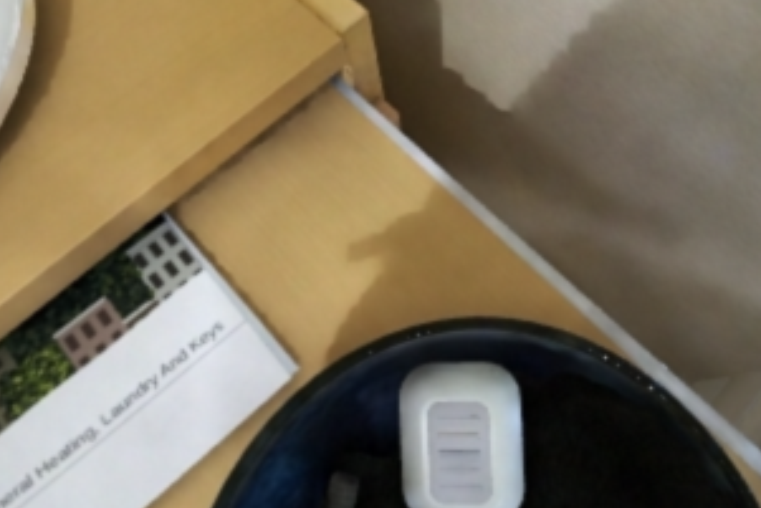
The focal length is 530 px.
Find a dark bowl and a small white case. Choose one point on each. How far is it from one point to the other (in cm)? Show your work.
Dark bowl: at (302, 430), depth ≈ 19.1 cm
Small white case: at (456, 398), depth ≈ 18.9 cm
Offset across the image ≈ 5.6 cm
Depth offset = 19.1 - 18.9 = 0.2 cm
Straight-line distance = sqrt(offset across the image^2 + depth offset^2) = sqrt(5.6^2 + 0.2^2) = 5.6 cm
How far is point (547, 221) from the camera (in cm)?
54.9
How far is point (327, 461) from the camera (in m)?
0.21
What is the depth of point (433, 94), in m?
0.54
